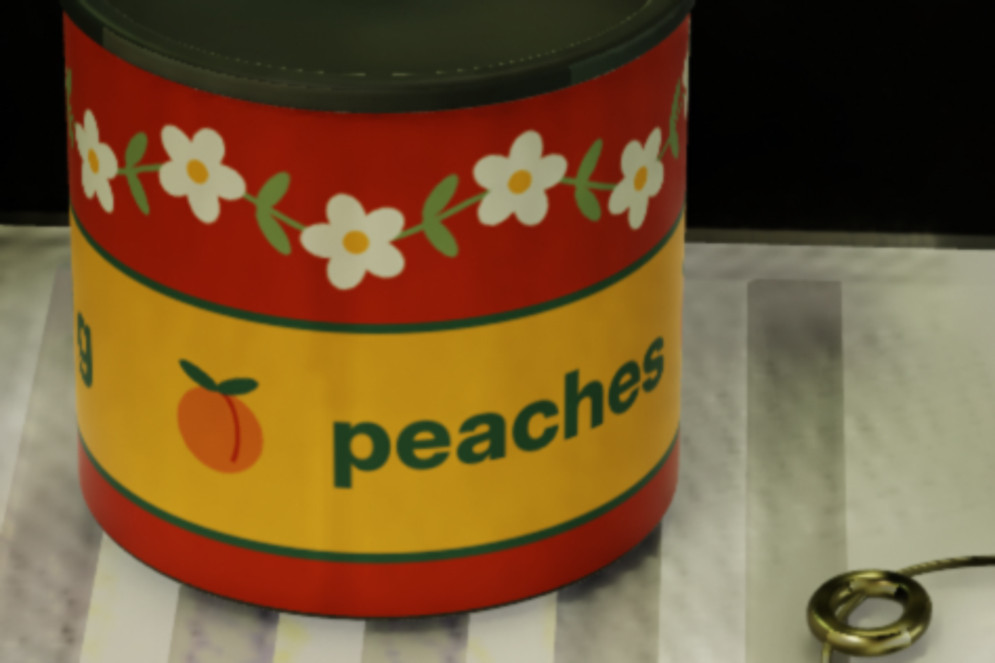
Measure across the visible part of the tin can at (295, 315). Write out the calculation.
True size ≈ 5.9 cm
Edges: (73, 315), (681, 317)
Size in pixels = sqrt((681 - 73)^2 + (317 - 315)^2) = 608 px
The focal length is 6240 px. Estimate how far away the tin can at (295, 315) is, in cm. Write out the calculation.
Depth = focal length * true size / size in pixels = 6240 * 5.9 / 608 = 60.6 cm
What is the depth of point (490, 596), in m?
0.602
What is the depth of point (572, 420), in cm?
59.7
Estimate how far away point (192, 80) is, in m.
0.574
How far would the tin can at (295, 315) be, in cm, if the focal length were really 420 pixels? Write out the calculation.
Depth = focal length * true size / size in pixels = 420 * 5.9 / 608 = 4.1 cm
